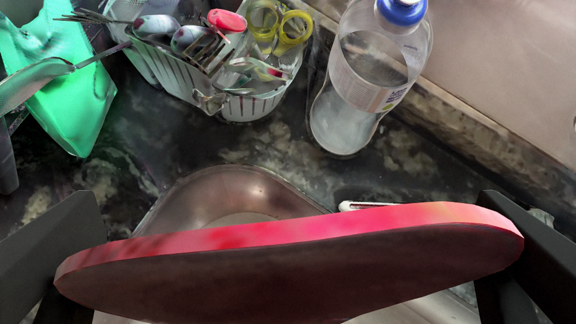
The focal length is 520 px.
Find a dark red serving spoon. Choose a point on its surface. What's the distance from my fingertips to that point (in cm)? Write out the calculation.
Where the fingertips would meet: at (286, 212), depth ≈ 10.8 cm
Dark red serving spoon: at (202, 283), depth ≈ 9.7 cm
Forward = object depth − fingertip depth = 9.7 − 10.8 = -1.1 cm
Right of the fingertips ≈ -1.6 cm
Down from the fingertips ≈ 1.2 cm
Total distance = √(forward² + right² + down²) = √((-1.1)² + (-1.6)² + 1.2²) = 2.3 cm
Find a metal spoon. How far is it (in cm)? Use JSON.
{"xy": [35, 80], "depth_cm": 34.7}
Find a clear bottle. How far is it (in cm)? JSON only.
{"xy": [356, 108], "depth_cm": 36.8}
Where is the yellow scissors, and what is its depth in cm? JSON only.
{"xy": [262, 39], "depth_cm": 42.6}
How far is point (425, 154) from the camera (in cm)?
49.4
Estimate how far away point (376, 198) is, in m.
0.481
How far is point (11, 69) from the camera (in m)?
0.364
